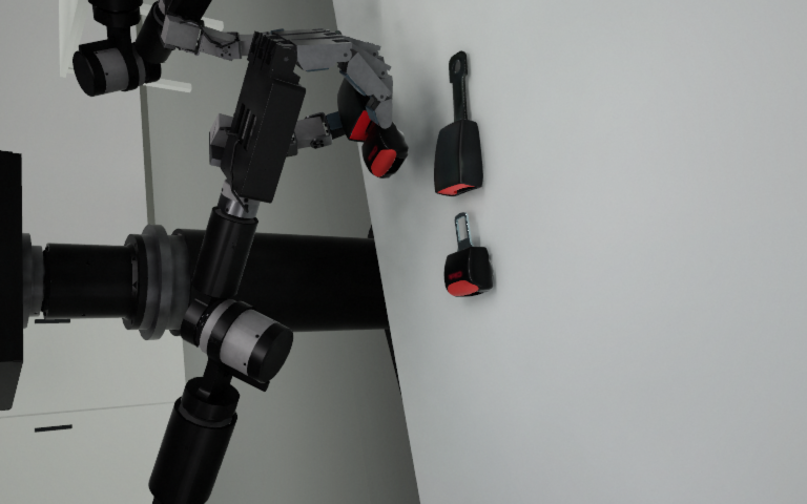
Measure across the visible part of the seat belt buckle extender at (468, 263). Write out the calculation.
True size ≈ 8.7 cm
Opposite edges: (468, 215), (468, 297)
Size in the image = 297 - 215 = 82 px
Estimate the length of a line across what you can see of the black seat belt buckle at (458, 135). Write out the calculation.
True size ≈ 16.0 cm
Opposite edges: (458, 51), (458, 195)
Size in the image = 195 - 51 = 144 px
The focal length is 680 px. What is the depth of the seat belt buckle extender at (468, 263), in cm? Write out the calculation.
Distance from the camera = focal length × true size / size in the image = 680 × 8.7 / 82 = 72.1 cm
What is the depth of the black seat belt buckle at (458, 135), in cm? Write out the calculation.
Distance from the camera = focal length × true size / size in the image = 680 × 16.0 / 144 = 75.6 cm
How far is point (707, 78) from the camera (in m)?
0.508
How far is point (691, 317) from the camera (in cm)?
51.2
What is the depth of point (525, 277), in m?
0.662
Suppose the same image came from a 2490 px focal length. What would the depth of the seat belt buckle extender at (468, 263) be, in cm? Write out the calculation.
Distance from the camera = focal length × true size / size in the image = 2490 × 8.7 / 82 = 264.2 cm
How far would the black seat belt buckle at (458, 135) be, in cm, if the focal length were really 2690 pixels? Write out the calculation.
Distance from the camera = focal length × true size / size in the image = 2690 × 16.0 / 144 = 298.9 cm
